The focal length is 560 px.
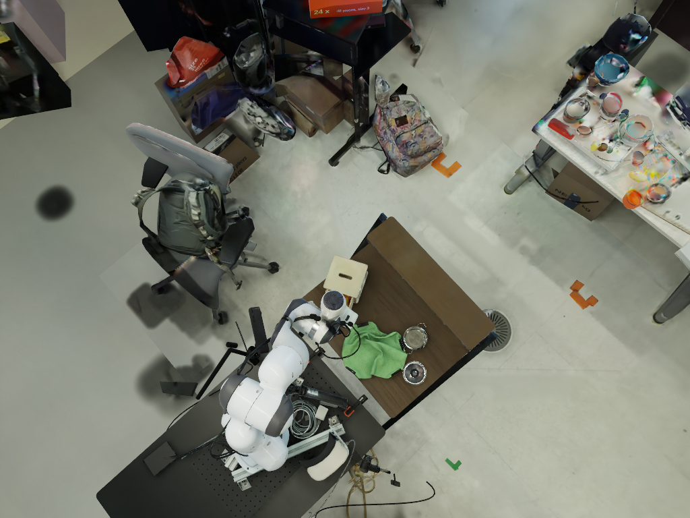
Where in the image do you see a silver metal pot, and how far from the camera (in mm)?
(412, 342), 2323 mm

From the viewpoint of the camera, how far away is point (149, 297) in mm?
3171

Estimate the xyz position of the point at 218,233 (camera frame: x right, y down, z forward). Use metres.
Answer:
(-0.588, -0.118, 2.586)

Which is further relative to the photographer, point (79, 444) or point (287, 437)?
point (79, 444)

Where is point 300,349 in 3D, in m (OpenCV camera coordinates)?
(-0.131, 0.265, 1.627)

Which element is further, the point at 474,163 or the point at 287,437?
the point at 474,163

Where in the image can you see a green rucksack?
(189, 214)

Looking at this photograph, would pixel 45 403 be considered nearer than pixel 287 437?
No

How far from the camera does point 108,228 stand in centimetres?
331.1

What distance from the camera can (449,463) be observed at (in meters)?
2.84

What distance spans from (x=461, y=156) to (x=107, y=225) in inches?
85.13

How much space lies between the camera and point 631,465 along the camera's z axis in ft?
9.19

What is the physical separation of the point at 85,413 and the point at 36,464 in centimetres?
34.3

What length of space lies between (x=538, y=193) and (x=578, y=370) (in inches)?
40.71

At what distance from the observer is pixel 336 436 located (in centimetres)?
214.4

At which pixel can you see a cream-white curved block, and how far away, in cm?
(329, 463), 203.1 cm

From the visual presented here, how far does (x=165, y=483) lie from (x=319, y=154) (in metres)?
2.03

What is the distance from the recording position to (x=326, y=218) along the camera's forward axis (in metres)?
3.27

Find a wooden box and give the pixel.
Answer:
(343,272)

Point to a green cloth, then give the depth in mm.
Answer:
(383, 347), 2293 mm

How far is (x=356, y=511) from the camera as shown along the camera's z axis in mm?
2785

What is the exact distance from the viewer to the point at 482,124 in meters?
3.42
